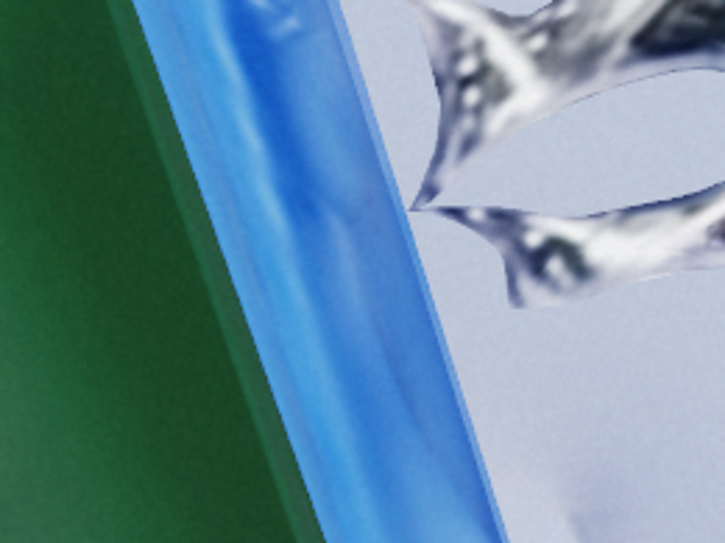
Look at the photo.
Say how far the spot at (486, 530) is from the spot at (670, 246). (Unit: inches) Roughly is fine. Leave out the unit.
5
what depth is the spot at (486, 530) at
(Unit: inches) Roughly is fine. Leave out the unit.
20
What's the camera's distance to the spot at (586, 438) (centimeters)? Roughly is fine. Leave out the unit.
48
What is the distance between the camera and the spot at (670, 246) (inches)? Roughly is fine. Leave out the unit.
17
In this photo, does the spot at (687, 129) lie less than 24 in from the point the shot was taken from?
yes
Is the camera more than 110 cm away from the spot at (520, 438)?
no
